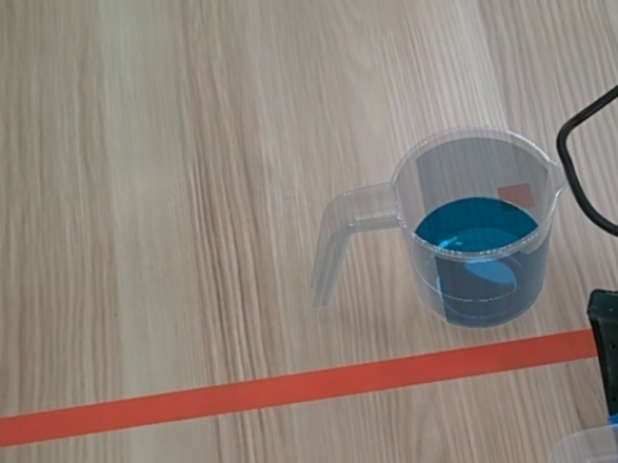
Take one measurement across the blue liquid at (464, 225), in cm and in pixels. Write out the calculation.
True size ≈ 12.6 cm
Opposite edges: (324, 209), (550, 235)
Apparent size = sqrt((550 - 324)^2 + (235 - 209)^2) = 227 px
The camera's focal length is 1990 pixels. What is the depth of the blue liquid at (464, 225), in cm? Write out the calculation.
Depth = focal length * true size / apparent size = 1990 * 12.6 / 227 = 110.5 cm
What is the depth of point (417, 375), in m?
1.12
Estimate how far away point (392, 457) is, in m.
1.09
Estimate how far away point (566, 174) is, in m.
1.03
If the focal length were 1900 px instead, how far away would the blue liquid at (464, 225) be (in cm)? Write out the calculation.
Depth = focal length * true size / apparent size = 1900 * 12.6 / 227 = 105.5 cm
